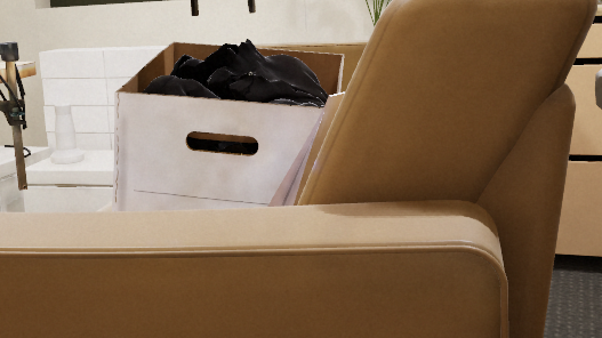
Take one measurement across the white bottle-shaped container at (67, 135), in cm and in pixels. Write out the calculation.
True size ≈ 21.5 cm
Edges: (67, 103), (67, 164)
Apparent size = 164 - 103 = 61 px
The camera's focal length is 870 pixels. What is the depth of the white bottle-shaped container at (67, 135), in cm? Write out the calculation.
Depth = focal length * true size / apparent size = 870 * 21.5 / 61 = 306.6 cm
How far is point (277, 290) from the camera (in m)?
0.516
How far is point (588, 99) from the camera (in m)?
2.314
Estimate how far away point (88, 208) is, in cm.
294.4
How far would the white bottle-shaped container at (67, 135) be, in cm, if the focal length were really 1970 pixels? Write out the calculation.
Depth = focal length * true size / apparent size = 1970 * 21.5 / 61 = 694.3 cm
